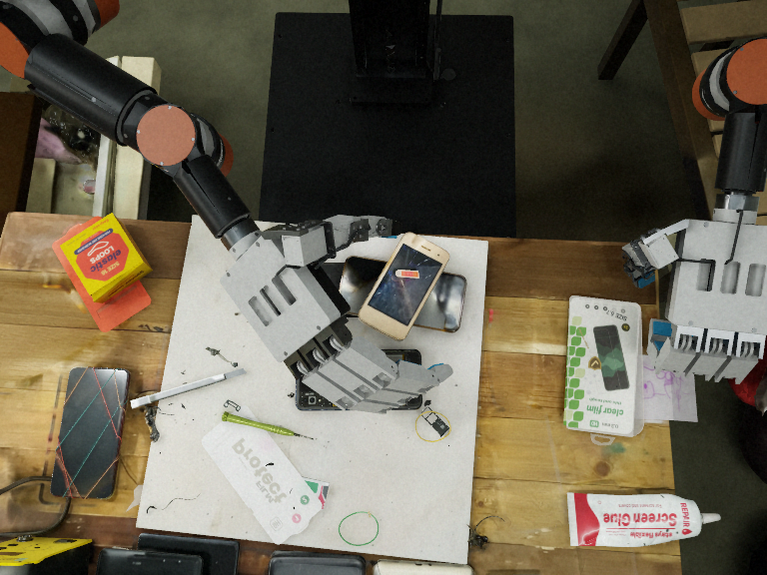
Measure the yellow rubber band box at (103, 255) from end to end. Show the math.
Real span ≈ 9.1 cm
Edges: (86, 228), (124, 288)
Span in the image = √((124 − 86)² + (288 − 228)²) = 71 px
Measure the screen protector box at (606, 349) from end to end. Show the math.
Real span ≈ 17.3 cm
Edges: (603, 433), (609, 299)
Span in the image = √((609 − 603)² + (433 − 299)²) = 134 px
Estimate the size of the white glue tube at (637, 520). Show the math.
Real span ≈ 15.1 cm
Edges: (569, 519), (703, 521)
Span in the image = √((703 − 569)² + (521 − 519)²) = 134 px
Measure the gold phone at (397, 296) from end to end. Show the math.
Real span ≈ 13.7 cm
Edges: (378, 332), (429, 240)
Span in the image = √((429 − 378)² + (332 − 240)²) = 105 px
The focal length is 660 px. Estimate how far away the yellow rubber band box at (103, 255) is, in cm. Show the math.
Distance = focal length × real span ÷ span in the image = 660 × 9.1 ÷ 71 = 84.6 cm
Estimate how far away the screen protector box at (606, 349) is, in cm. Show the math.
Distance = focal length × real span ÷ span in the image = 660 × 17.3 ÷ 134 = 85.2 cm
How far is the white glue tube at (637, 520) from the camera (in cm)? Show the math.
Distance = focal length × real span ÷ span in the image = 660 × 15.1 ÷ 134 = 74.4 cm
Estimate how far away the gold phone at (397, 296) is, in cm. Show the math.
Distance = focal length × real span ÷ span in the image = 660 × 13.7 ÷ 105 = 86.1 cm
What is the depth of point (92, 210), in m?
1.423
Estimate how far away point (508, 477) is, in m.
0.821
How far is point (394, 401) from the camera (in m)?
0.740
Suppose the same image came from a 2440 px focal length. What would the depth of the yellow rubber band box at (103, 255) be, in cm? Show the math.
Distance = focal length × real span ÷ span in the image = 2440 × 9.1 ÷ 71 = 312.7 cm
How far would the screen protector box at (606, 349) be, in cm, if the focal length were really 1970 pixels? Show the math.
Distance = focal length × real span ÷ span in the image = 1970 × 17.3 ÷ 134 = 254.3 cm
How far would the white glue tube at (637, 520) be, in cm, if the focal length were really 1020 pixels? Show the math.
Distance = focal length × real span ÷ span in the image = 1020 × 15.1 ÷ 134 = 114.9 cm
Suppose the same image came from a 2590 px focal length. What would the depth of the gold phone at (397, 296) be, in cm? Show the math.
Distance = focal length × real span ÷ span in the image = 2590 × 13.7 ÷ 105 = 337.9 cm
